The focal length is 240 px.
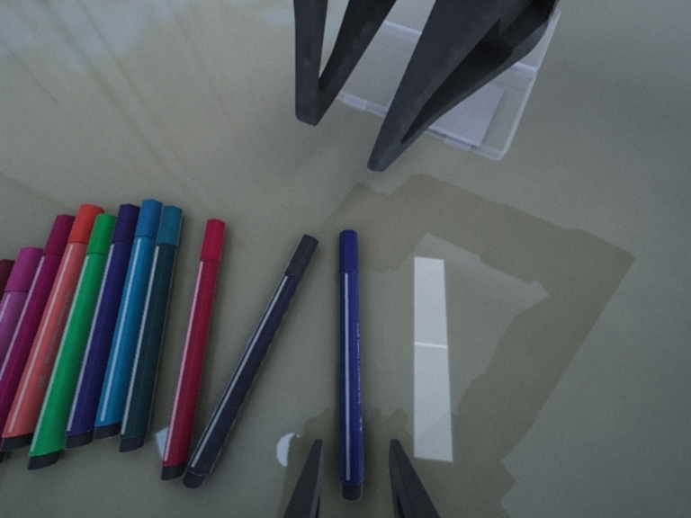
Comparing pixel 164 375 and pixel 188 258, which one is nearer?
pixel 164 375

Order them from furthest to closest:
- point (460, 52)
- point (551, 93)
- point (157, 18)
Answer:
point (157, 18) > point (551, 93) > point (460, 52)

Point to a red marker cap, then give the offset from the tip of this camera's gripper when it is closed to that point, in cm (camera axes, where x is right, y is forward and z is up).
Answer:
(214, 254), offset (-8.2, 4.3, 8.1)

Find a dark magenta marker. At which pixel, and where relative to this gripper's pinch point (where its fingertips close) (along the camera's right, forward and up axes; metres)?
(9, 376), offset (-0.168, 0.018, 0.021)

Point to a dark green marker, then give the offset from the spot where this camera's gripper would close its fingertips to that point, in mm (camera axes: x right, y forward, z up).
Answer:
(141, 411), offset (-101, 15, 6)

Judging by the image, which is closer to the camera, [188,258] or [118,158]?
[188,258]

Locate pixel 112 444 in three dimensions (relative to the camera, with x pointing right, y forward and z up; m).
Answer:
(-0.113, 0.115, -0.090)

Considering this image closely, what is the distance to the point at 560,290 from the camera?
144 mm

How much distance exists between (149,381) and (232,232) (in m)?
0.090

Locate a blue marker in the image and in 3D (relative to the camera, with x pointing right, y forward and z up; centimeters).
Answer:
(347,477), at (0.1, 10.3, -9.5)

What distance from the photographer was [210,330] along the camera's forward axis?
13.4 cm

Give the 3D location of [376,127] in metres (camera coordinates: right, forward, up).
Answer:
(0.025, 0.189, 0.105)

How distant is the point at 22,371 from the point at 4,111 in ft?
0.727

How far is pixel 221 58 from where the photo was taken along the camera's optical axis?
218mm

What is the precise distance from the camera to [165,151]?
17.9 cm

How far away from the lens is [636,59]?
0.728ft

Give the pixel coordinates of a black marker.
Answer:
(246, 372)

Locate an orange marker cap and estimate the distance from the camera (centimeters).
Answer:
[87, 218], 14.7 centimeters

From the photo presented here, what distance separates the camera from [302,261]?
5.41 inches

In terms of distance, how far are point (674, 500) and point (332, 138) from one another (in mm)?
271

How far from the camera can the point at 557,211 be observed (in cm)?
16.3

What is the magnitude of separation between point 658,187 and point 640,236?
0.050m

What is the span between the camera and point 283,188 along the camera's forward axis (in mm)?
168
